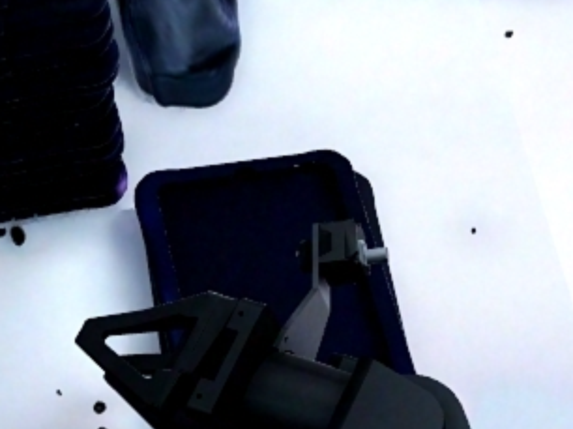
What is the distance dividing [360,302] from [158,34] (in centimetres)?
24.8

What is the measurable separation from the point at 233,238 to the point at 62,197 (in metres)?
0.120

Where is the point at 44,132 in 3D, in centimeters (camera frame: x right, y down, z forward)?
(-15.5, -5.3, 103.5)

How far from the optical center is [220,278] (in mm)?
1042

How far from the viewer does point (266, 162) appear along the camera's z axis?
1.082 metres

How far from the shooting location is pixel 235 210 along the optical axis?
3.519 ft

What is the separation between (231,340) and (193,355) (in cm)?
2.4

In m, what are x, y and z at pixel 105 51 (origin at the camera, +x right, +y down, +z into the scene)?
(-0.110, -0.099, 0.987)

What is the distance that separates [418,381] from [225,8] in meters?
0.496

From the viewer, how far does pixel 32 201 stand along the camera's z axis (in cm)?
107.2

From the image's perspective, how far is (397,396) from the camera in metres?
0.735

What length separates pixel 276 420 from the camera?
75.8 cm

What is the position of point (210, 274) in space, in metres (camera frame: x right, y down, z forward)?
(-0.049, 0.039, 1.042)

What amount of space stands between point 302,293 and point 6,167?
0.207 metres

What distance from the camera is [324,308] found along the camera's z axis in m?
0.818

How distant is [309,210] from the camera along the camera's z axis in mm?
1079

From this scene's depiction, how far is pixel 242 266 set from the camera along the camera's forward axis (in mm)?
1048
